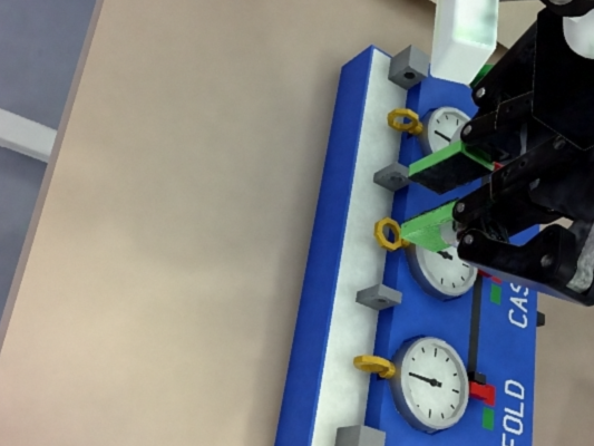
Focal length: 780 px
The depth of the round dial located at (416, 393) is 38.8 centimetres.
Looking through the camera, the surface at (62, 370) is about 34.5 centimetres away.
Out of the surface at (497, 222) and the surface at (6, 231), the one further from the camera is the surface at (6, 231).
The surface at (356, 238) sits 41.7 centimetres from the camera.
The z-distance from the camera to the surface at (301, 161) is 45.4 centimetres.
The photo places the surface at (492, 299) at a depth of 44.4 centimetres.
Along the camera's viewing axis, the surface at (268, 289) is 41.6 centimetres out.
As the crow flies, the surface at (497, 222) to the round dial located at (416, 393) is 10.3 centimetres.
